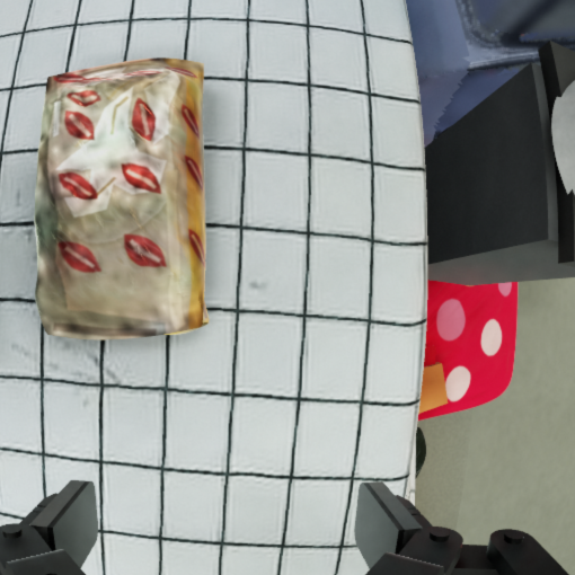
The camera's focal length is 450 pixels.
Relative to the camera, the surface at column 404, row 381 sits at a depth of 0.263m.
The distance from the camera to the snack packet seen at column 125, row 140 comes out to 0.206m.
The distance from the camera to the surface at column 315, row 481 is 0.253m.
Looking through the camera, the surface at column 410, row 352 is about 0.265m away.
